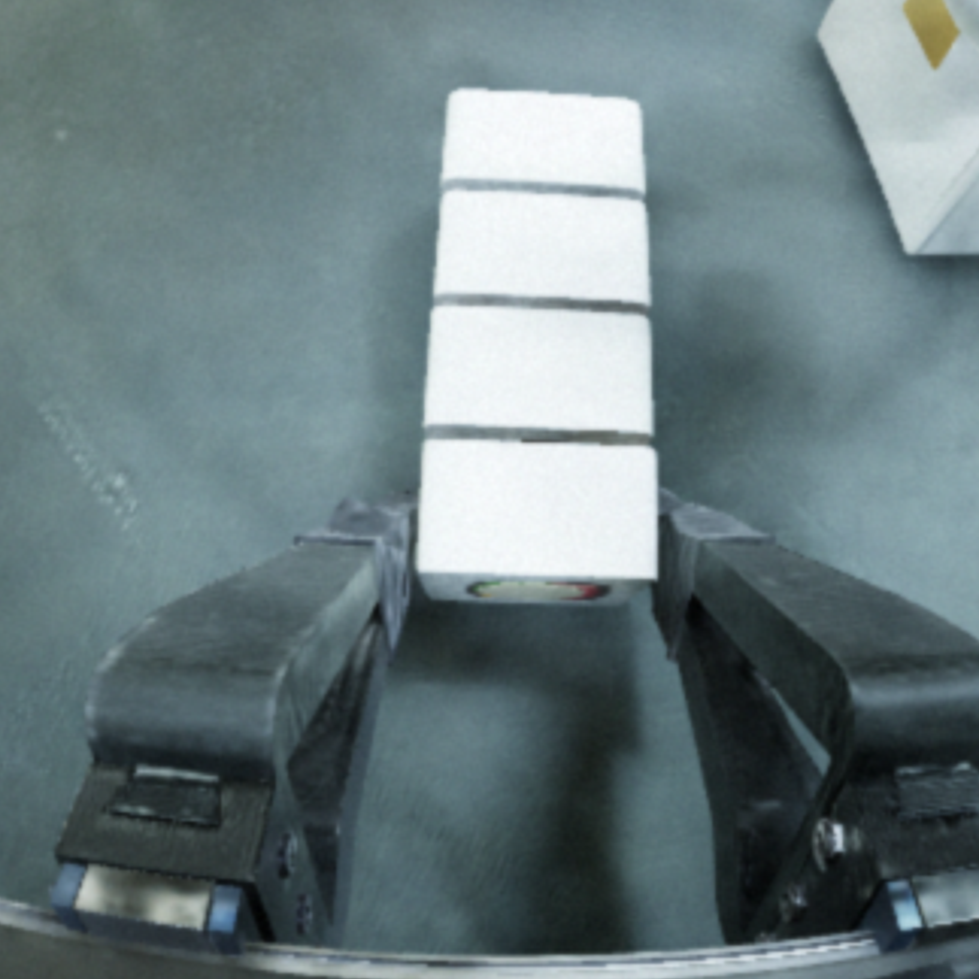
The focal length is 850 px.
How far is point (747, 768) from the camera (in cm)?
10.7
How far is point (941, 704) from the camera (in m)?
0.071
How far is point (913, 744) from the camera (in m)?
0.071
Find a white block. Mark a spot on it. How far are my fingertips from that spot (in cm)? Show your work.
Where the fingertips would meet: pixel (531, 512), depth ≈ 15.2 cm
White block: pixel (480, 143), depth ≈ 14.8 cm
Ahead = object depth - fingertip depth = 14.8 - 15.2 = -0.4 cm
Right of the fingertips ≈ -0.9 cm
Down from the fingertips ≈ -6.7 cm
Distance = √(ahead² + right² + down²) = √((-0.4)² + (-0.9)² + (-6.7)²) = 6.8 cm
